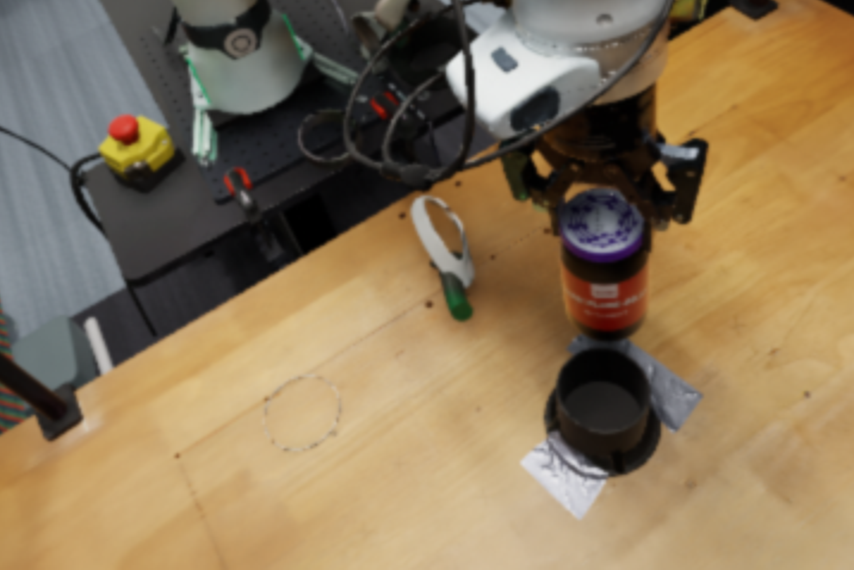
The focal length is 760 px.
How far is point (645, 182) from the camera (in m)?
0.530
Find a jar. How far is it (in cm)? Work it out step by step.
Location: (614, 292)
Edges: (563, 290), (648, 290)
Size in the image = 648 − 563 = 85 px
Physical size ≈ 6.7 cm
Distance = focal length × physical size ÷ size in the image = 760 × 6.7 ÷ 85 = 59.9 cm
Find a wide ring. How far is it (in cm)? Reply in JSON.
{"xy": [337, 160], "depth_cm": 98.8}
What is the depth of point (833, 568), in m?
0.592
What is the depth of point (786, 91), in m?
0.924
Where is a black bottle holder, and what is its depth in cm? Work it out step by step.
Location: (616, 411)
Edges: (546, 491), (648, 354)
Size in the image = √((648 − 546)² + (491 − 354)²) = 171 px
Physical size ≈ 16.6 cm
Distance = focal length × physical size ÷ size in the image = 760 × 16.6 ÷ 171 = 73.8 cm
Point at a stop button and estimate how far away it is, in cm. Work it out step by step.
Location: (137, 163)
Edges: (112, 121), (162, 181)
Size in the image = √((162 − 112)² + (181 − 121)²) = 78 px
Physical size ≈ 10.4 cm
Distance = focal length × physical size ÷ size in the image = 760 × 10.4 ÷ 78 = 101.3 cm
